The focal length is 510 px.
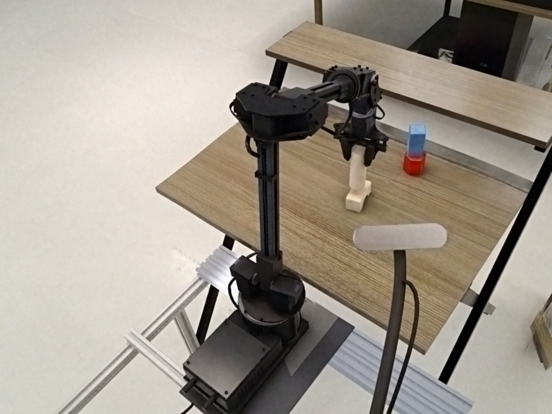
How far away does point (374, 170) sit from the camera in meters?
1.066

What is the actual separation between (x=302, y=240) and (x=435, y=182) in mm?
303

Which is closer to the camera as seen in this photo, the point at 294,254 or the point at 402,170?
the point at 294,254

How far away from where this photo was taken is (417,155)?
3.343 ft

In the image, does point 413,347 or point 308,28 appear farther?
point 308,28

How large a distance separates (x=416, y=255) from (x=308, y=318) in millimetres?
233

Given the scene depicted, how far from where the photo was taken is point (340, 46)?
116.6 centimetres

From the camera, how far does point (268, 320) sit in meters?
0.721

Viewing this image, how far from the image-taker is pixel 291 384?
0.758 metres

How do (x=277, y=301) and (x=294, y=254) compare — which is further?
(x=294, y=254)

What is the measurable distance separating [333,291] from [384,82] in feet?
1.511

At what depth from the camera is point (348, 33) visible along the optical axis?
1.201 m

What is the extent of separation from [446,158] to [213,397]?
2.233ft

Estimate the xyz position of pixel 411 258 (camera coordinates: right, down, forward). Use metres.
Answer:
(0.241, 0.092, 0.905)

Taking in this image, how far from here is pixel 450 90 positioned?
3.326ft

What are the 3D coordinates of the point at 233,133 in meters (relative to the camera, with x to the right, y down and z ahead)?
(-0.099, -0.172, 1.194)

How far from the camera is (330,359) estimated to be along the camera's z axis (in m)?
0.780

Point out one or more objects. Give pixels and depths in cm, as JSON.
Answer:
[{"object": "wooden bridge block", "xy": [354, 205], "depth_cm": 98.2}, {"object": "red hexagonal block", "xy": [410, 162], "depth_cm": 102.1}]
